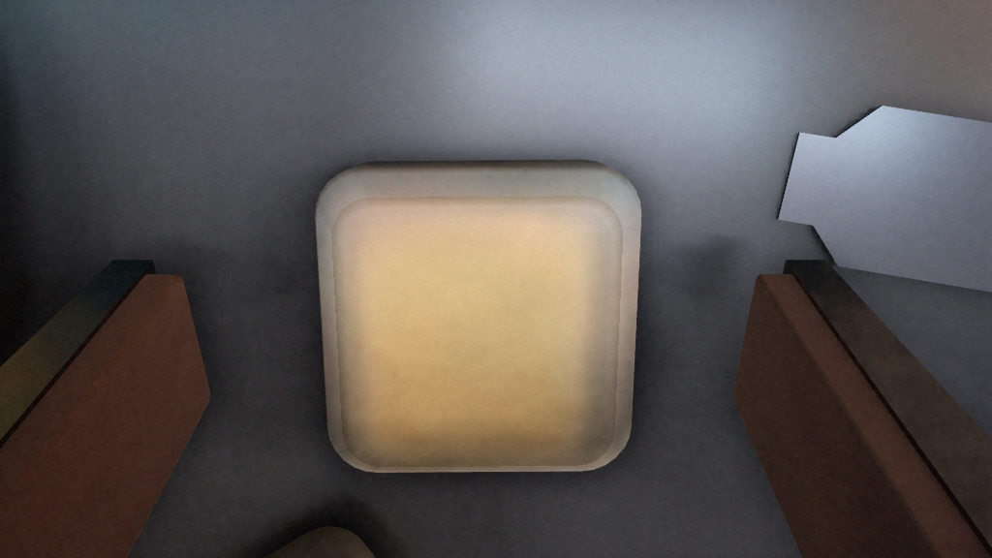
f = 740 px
[request] How about the cream rounded block at (533, 260), does it exceed 6 centimeters across?
[reply] Nope.
[request] For this image, determine the depth of the grey slot cover bracket. Reply in plain English.
[reply] The depth is 8.3 centimeters.
[request] Work out how far the cream rounded block at (533, 260) is from the camera's viewpoint. Reply in plain English.
[reply] Roughly 7.3 centimeters from the viewpoint.
[request] How far is it from the grey slot cover bracket at (868, 185) over to the cream rounded block at (533, 260)? Reply in plain English.
[reply] Looks like 4.1 centimeters.
